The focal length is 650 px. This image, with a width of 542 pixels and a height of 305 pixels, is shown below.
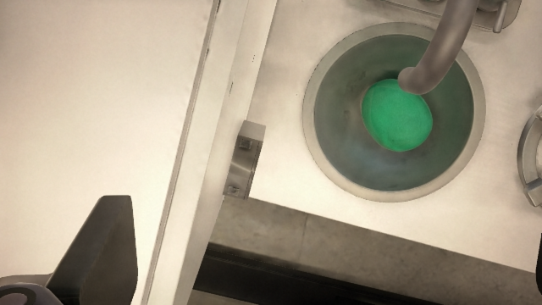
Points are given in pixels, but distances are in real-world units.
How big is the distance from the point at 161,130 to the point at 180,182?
0.02m

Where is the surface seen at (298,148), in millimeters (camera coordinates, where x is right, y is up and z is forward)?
(25, 4, 599)

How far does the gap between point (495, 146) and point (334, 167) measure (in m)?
0.15

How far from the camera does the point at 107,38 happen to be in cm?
20.4

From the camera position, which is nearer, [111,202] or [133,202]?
[111,202]

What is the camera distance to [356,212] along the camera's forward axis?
0.61m

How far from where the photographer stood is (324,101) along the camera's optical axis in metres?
0.62

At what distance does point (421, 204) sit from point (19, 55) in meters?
0.46

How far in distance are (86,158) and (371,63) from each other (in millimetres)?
454

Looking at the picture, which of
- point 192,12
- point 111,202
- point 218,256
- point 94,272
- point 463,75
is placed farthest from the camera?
point 218,256

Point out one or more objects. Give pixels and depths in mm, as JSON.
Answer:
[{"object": "grey faucet", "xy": [445, 41], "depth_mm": 413}, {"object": "green plushy", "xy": [400, 131], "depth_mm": 595}]

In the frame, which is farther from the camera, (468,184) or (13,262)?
(468,184)

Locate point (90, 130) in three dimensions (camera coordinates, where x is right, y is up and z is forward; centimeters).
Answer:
(-5.9, 0.7, 21.1)

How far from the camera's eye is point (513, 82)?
0.58 metres

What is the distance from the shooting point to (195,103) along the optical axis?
206mm

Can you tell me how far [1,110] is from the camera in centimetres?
21.0

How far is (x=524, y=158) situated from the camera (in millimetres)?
582

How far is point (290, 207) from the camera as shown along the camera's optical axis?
611 mm
